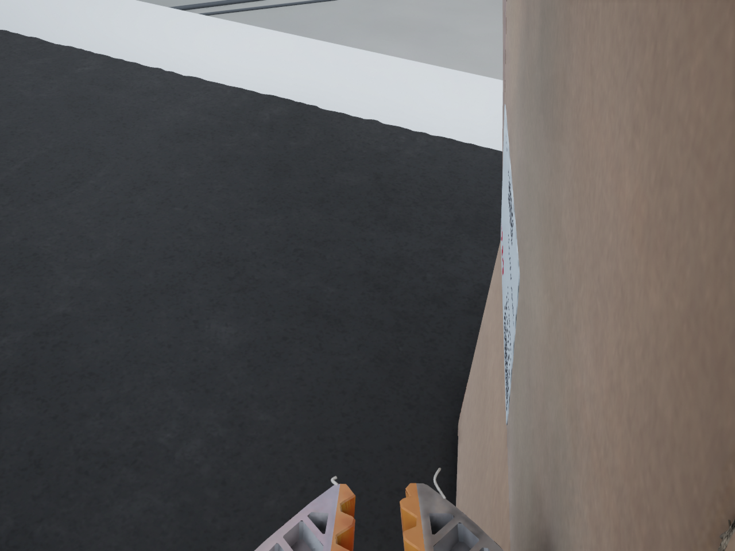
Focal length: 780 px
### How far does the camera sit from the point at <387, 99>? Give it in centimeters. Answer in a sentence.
Measured from the camera, the point at <387, 99> is 51.8 cm away.

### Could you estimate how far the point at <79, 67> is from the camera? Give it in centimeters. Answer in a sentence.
Measured from the camera, the point at <79, 67> is 49.9 cm away.

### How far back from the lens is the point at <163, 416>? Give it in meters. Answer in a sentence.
Measured from the camera, the point at <163, 416> is 0.282 m away.

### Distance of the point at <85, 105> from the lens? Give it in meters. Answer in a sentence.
The z-distance from the camera to the point at <85, 105> is 0.459 m.

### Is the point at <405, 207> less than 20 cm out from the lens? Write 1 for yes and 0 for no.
0

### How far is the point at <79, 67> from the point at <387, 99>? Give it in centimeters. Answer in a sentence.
Measured in 3D, the distance from the point at <79, 67> to the point at <387, 99> is 19.9 cm.

